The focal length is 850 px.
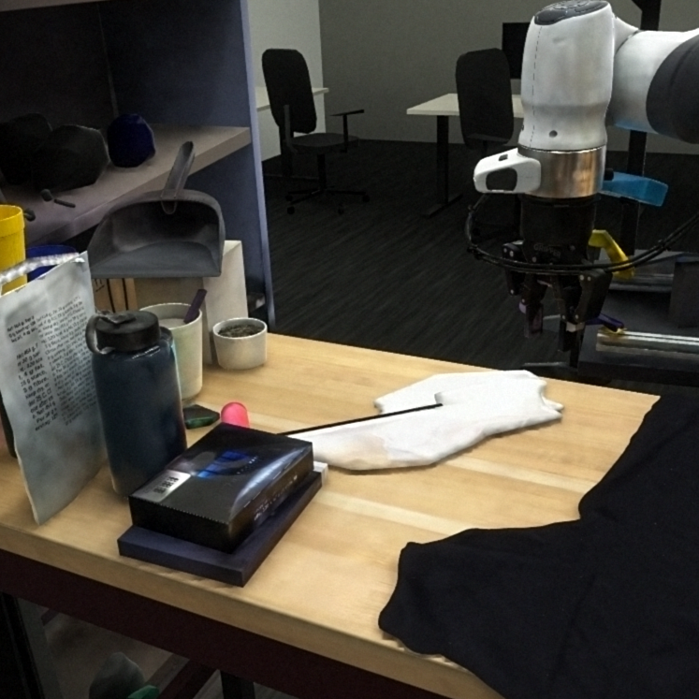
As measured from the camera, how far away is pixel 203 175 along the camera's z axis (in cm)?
218.3

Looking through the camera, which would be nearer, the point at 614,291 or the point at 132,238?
the point at 132,238

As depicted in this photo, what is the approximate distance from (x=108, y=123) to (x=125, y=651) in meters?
1.350

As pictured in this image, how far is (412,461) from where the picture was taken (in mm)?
1030

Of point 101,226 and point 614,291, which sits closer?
point 101,226

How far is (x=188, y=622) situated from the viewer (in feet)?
2.898

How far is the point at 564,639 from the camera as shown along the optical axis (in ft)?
2.478

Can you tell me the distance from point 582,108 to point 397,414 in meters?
0.482

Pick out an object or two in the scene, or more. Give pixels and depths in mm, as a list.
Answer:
- small dark block (203,418): 1145 mm
- black box (240,498): 879 mm
- dark flat box (241,568): 834 mm
- grey dustpan (191,230): 1425 mm
- white cloth (429,412): 1143 mm

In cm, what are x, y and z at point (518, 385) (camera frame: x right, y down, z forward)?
(23.9, 5.2, 120.3)

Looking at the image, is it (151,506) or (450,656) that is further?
(151,506)

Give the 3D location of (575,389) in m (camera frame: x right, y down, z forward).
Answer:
(0.318, 0.057, 1.203)

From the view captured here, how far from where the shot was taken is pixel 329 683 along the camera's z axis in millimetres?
823

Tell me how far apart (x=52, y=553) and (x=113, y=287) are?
963 millimetres

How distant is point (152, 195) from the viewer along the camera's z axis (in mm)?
1367

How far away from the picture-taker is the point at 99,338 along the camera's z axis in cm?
91.7

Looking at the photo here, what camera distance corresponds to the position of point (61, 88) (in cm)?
207.0

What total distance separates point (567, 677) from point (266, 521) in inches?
13.54
